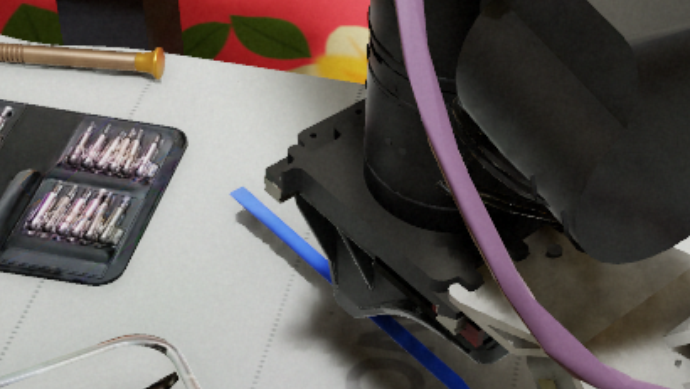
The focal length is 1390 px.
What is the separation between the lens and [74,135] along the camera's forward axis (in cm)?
63.6

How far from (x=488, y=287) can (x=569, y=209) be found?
95 mm

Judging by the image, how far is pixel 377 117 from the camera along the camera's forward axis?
42.0cm

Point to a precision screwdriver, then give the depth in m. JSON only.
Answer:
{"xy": [143, 59], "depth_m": 0.665}

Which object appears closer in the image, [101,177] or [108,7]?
[101,177]

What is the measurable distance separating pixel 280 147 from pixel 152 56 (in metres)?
0.079

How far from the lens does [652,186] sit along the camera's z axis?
1.094 ft

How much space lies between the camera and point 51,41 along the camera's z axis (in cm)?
96.7

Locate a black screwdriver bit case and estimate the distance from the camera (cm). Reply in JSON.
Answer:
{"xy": [61, 197], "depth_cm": 60.0}

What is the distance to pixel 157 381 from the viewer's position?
1.615ft

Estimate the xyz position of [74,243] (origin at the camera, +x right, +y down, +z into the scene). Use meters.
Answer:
(-0.111, 0.020, 0.585)

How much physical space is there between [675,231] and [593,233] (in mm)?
30

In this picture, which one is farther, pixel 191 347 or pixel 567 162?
pixel 191 347

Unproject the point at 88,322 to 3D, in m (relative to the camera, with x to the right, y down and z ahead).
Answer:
(-0.101, 0.051, 0.556)

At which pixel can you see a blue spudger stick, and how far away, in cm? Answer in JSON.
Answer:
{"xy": [409, 347], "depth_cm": 52.4}

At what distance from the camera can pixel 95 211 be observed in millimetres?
597

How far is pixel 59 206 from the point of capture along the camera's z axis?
595mm

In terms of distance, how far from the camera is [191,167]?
62.5 cm

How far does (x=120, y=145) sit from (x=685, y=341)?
12.13 inches
